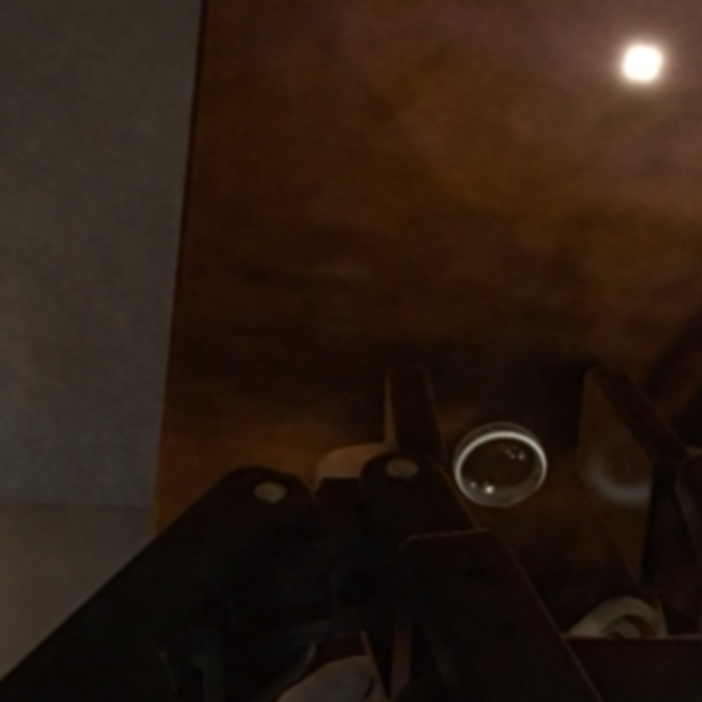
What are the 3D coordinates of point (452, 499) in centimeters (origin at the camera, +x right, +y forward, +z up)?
(1.3, 11.9, -1.9)

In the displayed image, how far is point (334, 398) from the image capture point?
0.177 m

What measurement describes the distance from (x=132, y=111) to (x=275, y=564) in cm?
87.2

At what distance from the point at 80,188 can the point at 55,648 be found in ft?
3.023

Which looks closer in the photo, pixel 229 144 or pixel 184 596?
pixel 184 596

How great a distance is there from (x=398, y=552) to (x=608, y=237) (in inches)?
3.21

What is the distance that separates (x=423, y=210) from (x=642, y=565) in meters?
0.068

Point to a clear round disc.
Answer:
[485, 475]

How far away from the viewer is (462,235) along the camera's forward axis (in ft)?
0.530

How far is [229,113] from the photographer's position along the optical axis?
15.0 centimetres

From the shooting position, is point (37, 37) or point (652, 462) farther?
point (37, 37)

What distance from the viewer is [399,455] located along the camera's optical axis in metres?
0.129

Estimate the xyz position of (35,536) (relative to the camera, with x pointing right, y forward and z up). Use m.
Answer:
(-0.408, 1.176, -0.238)

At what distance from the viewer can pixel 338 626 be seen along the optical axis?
0.125m

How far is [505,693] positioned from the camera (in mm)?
82

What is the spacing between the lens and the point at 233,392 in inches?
6.91

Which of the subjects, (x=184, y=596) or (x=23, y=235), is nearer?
(x=184, y=596)

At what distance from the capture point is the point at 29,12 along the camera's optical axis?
86.6cm
